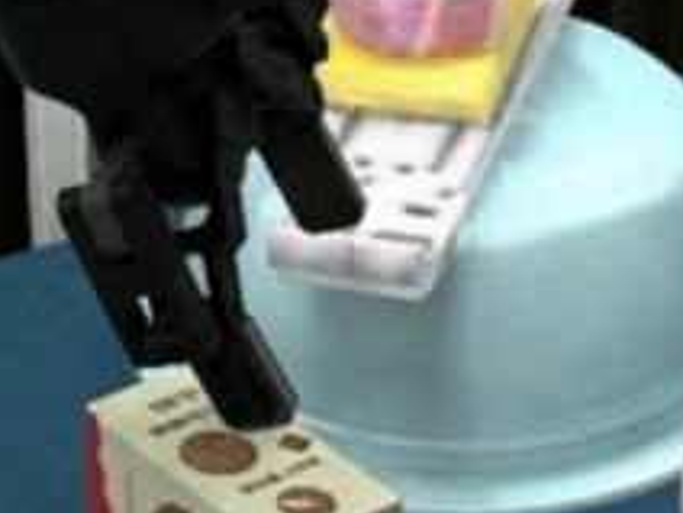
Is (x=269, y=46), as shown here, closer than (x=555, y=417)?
Yes

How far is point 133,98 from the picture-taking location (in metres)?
1.07

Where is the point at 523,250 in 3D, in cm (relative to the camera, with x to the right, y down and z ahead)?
(6.5, -0.2, 138.3)

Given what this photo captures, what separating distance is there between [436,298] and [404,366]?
0.03 metres

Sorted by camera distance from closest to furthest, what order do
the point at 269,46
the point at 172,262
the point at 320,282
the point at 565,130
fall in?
1. the point at 172,262
2. the point at 269,46
3. the point at 320,282
4. the point at 565,130

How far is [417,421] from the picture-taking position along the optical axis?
1.40 metres

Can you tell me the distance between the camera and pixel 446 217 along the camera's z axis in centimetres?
135.6

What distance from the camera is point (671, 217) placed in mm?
1411

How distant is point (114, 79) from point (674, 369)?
421mm

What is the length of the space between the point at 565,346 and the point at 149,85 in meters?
0.36

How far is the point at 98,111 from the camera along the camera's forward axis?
1.07 meters

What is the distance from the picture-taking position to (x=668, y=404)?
1.43m

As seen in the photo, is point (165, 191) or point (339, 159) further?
point (339, 159)

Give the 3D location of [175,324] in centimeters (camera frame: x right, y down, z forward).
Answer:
(-4.6, 1.9, 107.7)

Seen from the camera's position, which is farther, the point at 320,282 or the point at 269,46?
the point at 320,282

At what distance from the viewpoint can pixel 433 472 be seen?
4.627 feet

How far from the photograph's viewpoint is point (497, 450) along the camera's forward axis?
4.613ft

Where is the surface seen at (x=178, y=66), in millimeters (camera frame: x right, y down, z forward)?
(-46, -54, 1091)

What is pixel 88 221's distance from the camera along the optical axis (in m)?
1.06

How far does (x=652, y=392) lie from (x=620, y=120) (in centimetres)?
10.4

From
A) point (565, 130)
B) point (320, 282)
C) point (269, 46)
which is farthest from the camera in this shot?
point (565, 130)

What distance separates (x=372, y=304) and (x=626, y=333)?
9.7 centimetres

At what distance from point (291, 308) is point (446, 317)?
0.06 m
